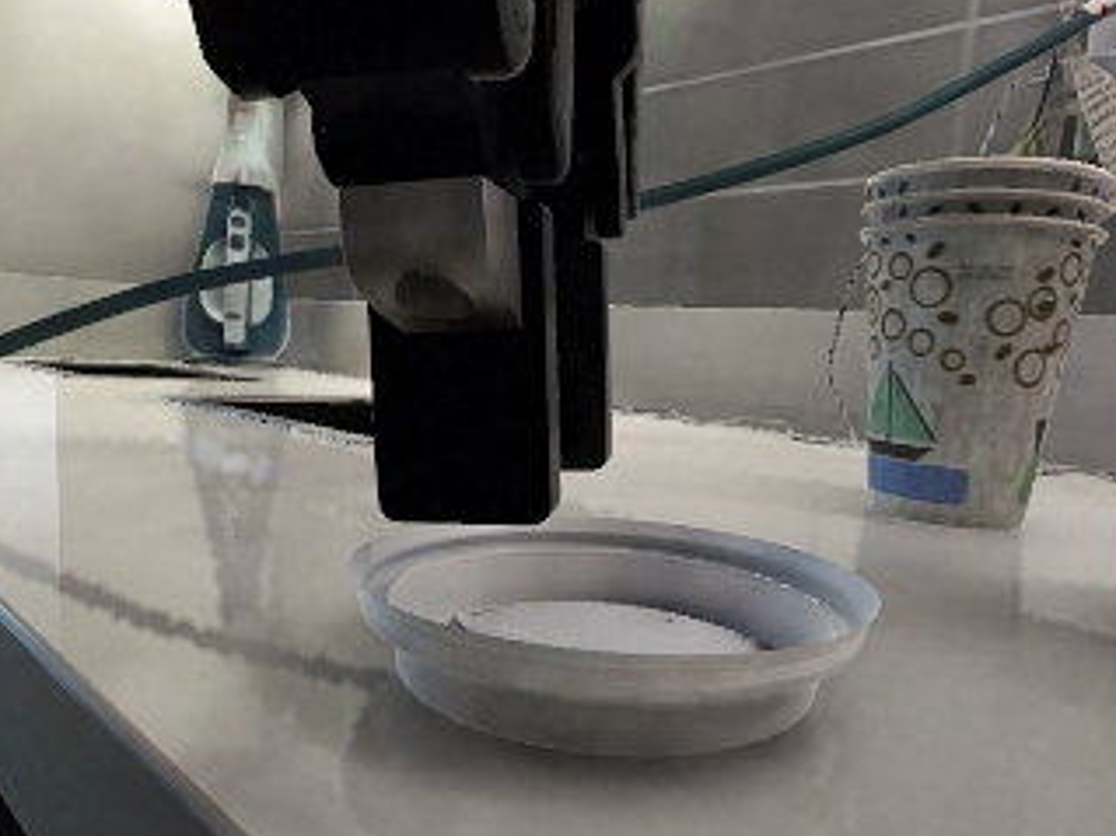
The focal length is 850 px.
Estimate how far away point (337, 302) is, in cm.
117.3
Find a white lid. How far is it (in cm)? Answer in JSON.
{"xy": [739, 606], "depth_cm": 18.1}
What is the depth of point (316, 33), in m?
0.07
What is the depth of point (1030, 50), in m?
0.42
